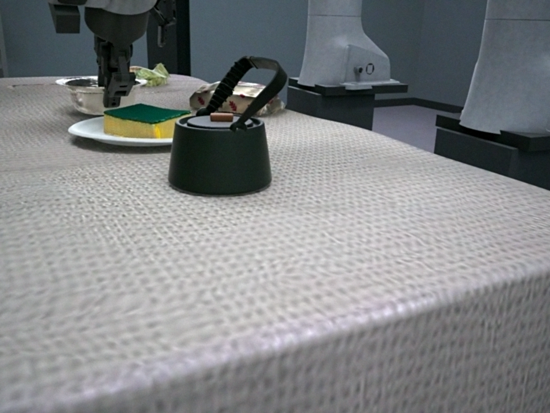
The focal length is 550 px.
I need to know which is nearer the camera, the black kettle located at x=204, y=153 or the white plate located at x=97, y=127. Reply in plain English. Weighing the black kettle located at x=204, y=153 against the white plate located at x=97, y=127 for camera distance, the nearer is the black kettle.
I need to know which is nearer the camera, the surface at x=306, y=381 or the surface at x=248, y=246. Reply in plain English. Weighing the surface at x=306, y=381 against the surface at x=248, y=246 for camera distance, the nearer is the surface at x=306, y=381.
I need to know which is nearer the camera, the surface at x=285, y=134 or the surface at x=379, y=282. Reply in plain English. Weighing the surface at x=285, y=134 against the surface at x=379, y=282 for camera distance, the nearer is the surface at x=379, y=282.
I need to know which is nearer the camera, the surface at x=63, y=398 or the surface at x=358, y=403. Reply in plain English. Weighing the surface at x=63, y=398 against the surface at x=358, y=403 for camera distance, the nearer is the surface at x=63, y=398.
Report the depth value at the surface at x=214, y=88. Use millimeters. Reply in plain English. Seen from the camera, the surface at x=214, y=88 lies at a depth of 865 millimeters.
